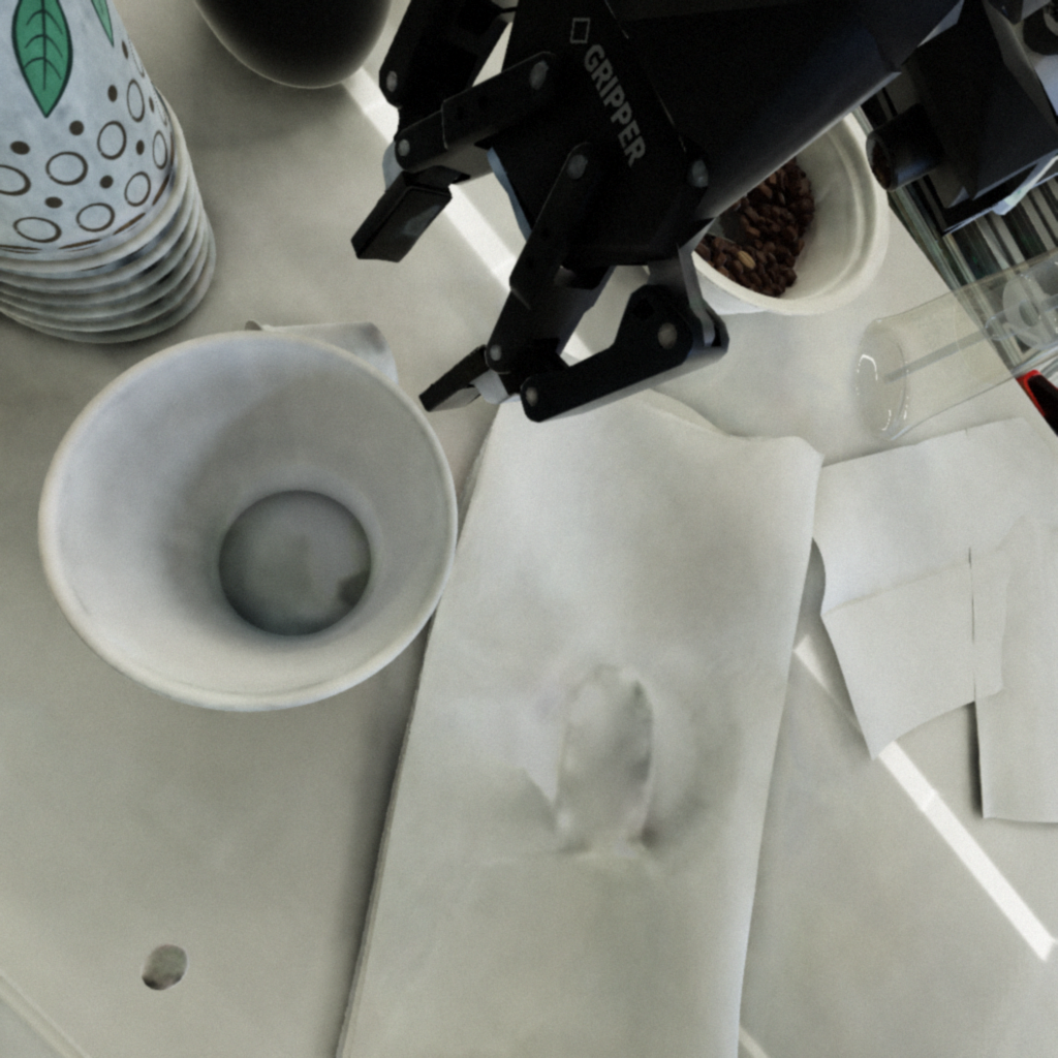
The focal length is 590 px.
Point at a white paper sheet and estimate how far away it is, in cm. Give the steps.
Position in the image: (869, 537)
Opposite edges: (914, 445), (980, 698)
Size in pixels = sqrt((980 - 914)**2 + (698 - 445)**2) = 261 px
True size ~ 15.5 cm
Distance = focal length * true size / size in pixels = 590 * 15.5 / 261 = 35.0 cm
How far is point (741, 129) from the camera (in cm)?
12.9
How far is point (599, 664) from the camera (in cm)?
27.6
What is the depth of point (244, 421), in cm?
17.7
